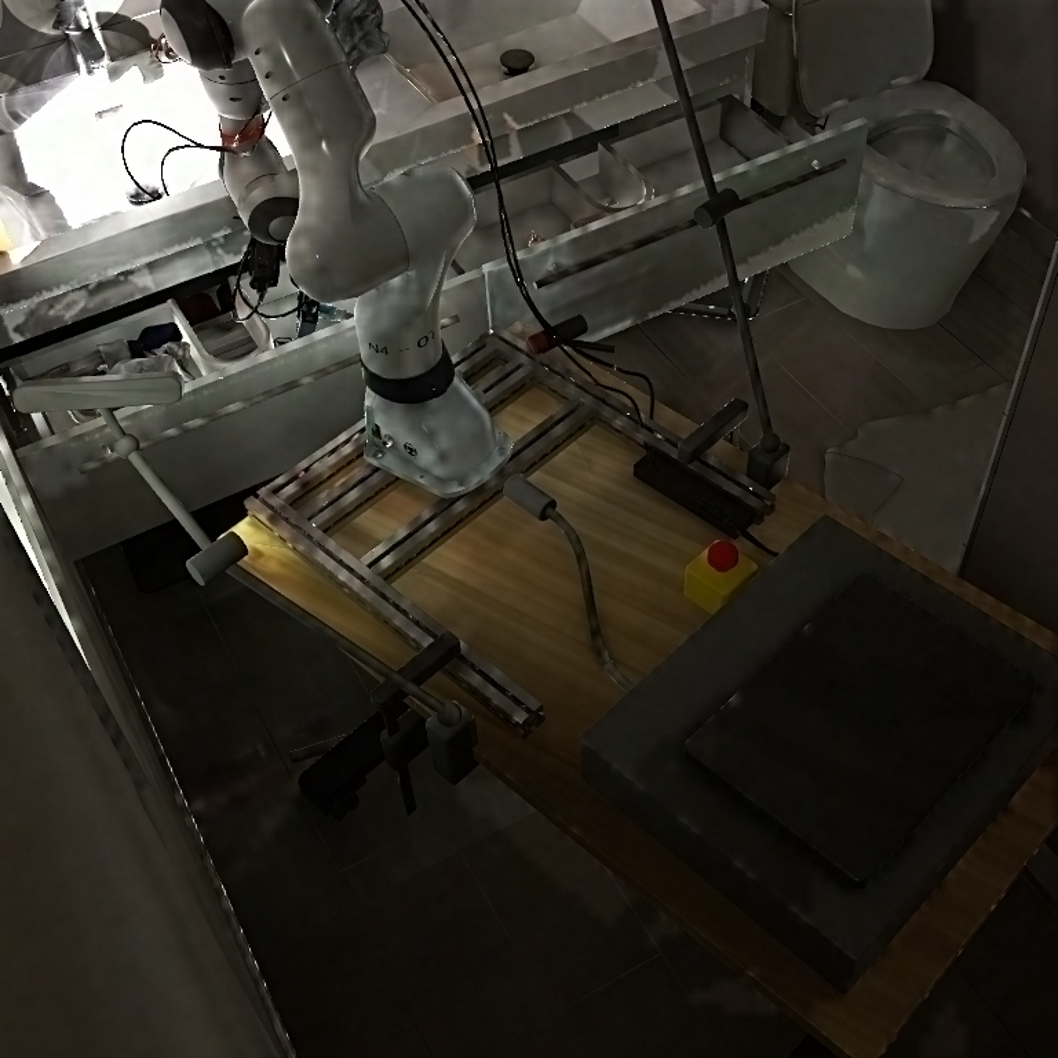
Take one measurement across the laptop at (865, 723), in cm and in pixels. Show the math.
Actual span ≈ 24.1 cm
Opposite edges: (782, 650), (946, 794)
Apparent span = sqrt((946 - 782)^2 + (794 - 650)^2) = 218 px
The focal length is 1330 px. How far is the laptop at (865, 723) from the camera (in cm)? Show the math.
Depth = focal length * actual span / apparent span = 1330 * 24.1 / 218 = 147.0 cm
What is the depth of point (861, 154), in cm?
232.5
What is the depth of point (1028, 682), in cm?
149.6
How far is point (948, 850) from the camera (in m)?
1.390
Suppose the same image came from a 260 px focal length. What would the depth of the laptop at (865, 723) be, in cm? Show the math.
Depth = focal length * actual span / apparent span = 260 * 24.1 / 218 = 28.7 cm
